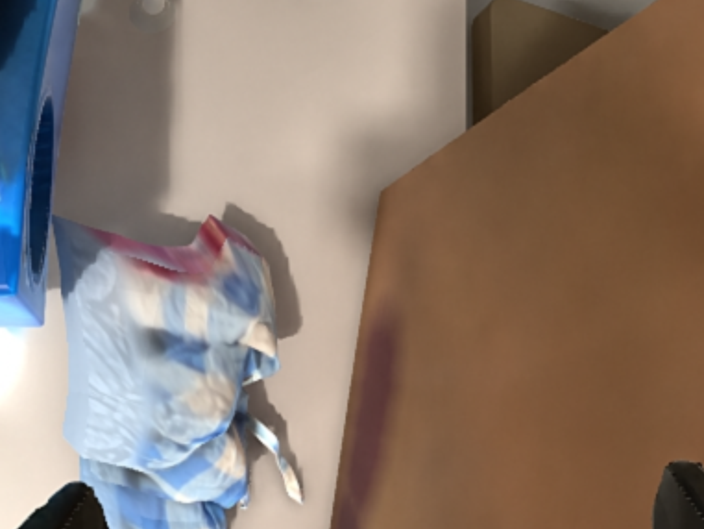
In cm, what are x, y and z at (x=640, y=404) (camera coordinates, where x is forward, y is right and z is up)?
(21.6, 9.1, -4.6)

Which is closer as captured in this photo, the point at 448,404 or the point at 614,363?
the point at 614,363

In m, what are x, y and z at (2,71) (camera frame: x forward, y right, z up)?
(0.292, -0.159, 0.084)

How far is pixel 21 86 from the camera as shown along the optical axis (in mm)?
293

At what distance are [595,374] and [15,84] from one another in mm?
269

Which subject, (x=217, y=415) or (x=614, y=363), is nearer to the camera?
(x=614, y=363)

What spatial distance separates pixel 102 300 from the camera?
0.389 metres

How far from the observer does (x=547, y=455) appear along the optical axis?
26.2cm

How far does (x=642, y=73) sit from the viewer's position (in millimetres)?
247

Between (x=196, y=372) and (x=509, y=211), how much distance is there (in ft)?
0.609

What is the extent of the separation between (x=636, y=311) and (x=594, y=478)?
5.9cm

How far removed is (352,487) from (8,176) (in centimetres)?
29.8

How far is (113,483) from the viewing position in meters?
0.401

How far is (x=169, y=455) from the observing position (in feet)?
1.256

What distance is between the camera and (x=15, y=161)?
0.285 m

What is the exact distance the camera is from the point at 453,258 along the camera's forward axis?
0.388m

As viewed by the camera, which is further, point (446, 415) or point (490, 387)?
point (446, 415)
